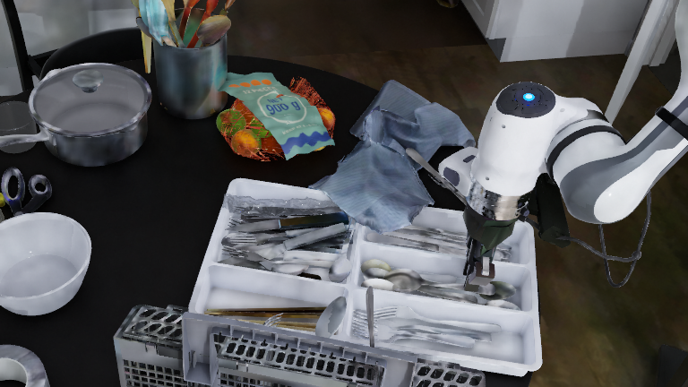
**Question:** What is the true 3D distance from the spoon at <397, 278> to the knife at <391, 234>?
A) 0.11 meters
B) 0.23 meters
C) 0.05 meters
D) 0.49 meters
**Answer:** A

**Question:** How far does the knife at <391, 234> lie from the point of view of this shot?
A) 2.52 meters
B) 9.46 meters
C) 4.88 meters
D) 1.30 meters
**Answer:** D

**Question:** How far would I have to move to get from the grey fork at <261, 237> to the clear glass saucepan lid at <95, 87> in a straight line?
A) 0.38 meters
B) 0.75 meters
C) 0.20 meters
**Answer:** A

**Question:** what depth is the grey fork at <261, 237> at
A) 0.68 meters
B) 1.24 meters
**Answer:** B

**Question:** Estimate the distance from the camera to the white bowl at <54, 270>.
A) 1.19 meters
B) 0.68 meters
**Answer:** A

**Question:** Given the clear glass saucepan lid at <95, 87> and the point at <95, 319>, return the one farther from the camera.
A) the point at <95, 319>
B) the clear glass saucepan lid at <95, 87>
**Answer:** B

